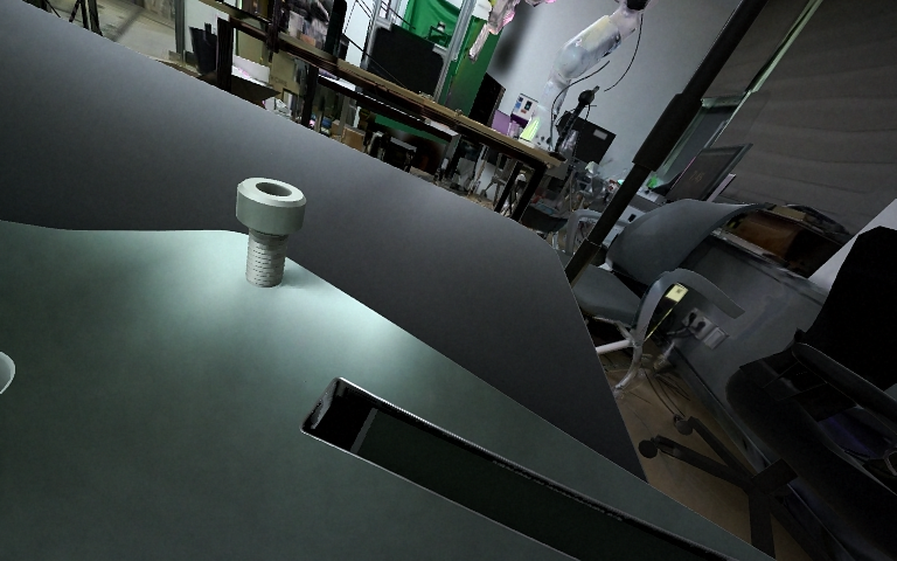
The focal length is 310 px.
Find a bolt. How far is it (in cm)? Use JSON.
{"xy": [257, 202], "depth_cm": 6.0}
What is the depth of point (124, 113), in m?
0.177
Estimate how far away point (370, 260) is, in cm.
14.5
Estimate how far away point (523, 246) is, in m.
0.257
